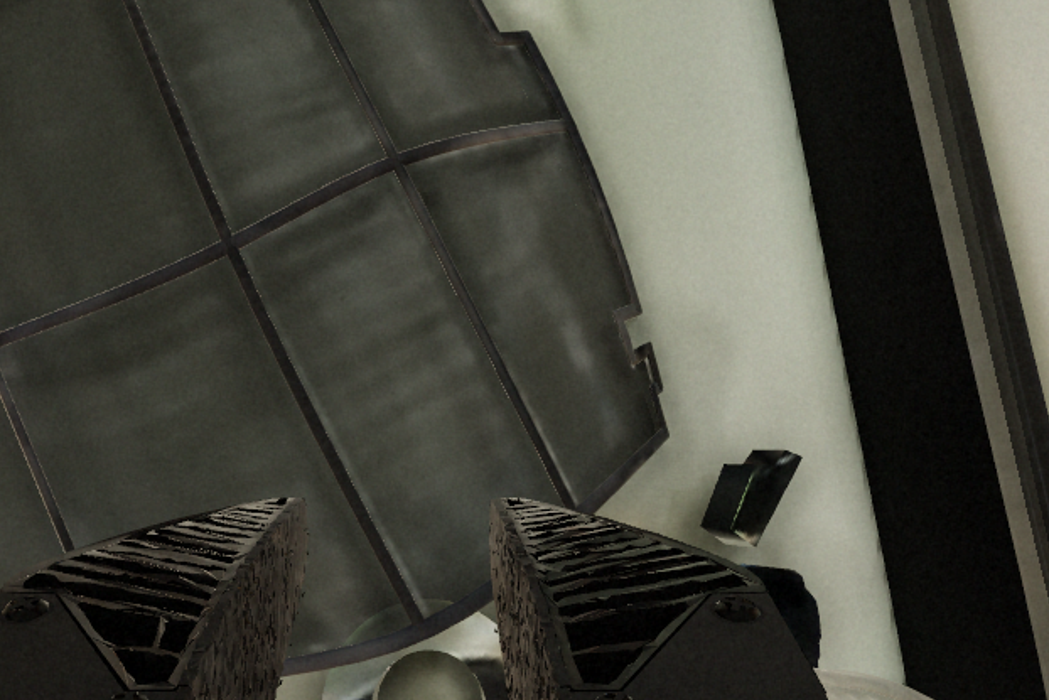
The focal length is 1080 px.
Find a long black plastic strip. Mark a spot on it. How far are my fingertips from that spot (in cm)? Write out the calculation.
Where the fingertips would meet: at (398, 526), depth ≈ 17.0 cm
Long black plastic strip: at (884, 139), depth ≈ 28.9 cm
Ahead = object depth − fingertip depth = 28.9 − 17.0 = 11.9 cm
Right of the fingertips ≈ 12.7 cm
Down from the fingertips ≈ -7.8 cm
Total distance = √(ahead² + right² + down²) = √(11.9² + 12.7² + (-7.8)²) = 19.1 cm
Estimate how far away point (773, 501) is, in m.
0.277
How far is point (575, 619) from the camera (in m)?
0.114
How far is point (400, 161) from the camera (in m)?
0.292
